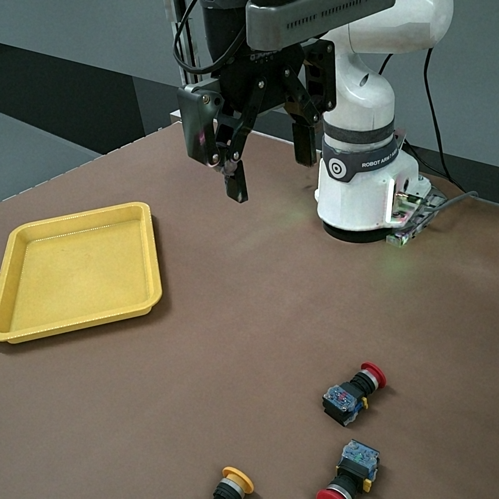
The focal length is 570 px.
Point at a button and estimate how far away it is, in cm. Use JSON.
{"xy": [337, 407], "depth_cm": 66.0}
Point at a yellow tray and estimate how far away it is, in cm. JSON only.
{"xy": [105, 243], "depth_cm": 105.3}
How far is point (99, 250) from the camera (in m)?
1.038
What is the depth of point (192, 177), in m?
1.240
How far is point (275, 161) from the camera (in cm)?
126.1
